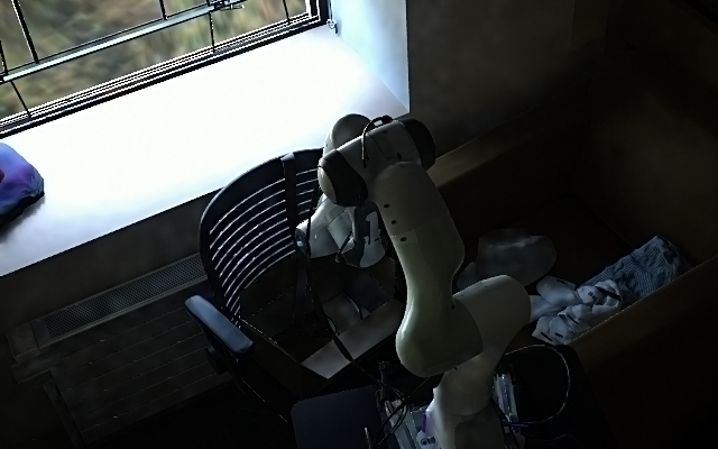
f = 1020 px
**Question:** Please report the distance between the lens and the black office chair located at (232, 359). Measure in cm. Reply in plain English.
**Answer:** It's roughly 249 centimetres from the lens.

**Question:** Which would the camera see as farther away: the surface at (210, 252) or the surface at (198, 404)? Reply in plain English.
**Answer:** The surface at (198, 404), I'd say.

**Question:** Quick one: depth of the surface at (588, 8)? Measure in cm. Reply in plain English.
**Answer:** The depth is 297 centimetres.

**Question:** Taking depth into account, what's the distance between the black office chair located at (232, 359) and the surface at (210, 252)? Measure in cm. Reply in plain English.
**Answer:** The distance is about 30 centimetres.

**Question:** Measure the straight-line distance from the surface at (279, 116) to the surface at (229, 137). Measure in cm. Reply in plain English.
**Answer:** That's roughly 15 centimetres.

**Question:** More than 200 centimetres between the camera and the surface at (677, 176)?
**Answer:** Yes.

